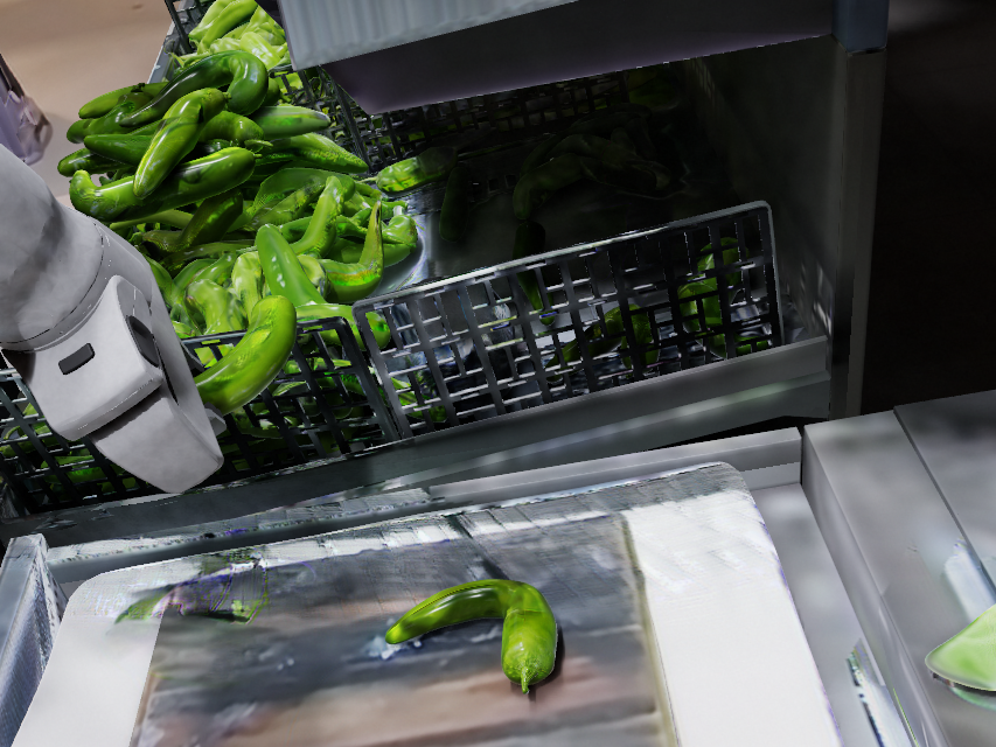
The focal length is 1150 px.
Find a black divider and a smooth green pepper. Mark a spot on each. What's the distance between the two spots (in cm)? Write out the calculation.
Black divider: at (681, 358), depth ≈ 103.0 cm
Smooth green pepper: at (245, 357), depth ≈ 79.8 cm
Offset across the image ≈ 32.0 cm
Depth offset = 103.0 - 79.8 = 23.2 cm
Straight-line distance = √(offset across the image² + depth offset²) = √(32.0² + 23.2²) = 39.5 cm
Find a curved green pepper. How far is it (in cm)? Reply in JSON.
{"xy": [496, 599], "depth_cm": 88.9}
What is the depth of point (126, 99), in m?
1.242
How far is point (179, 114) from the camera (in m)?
1.132
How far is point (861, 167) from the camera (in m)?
0.903
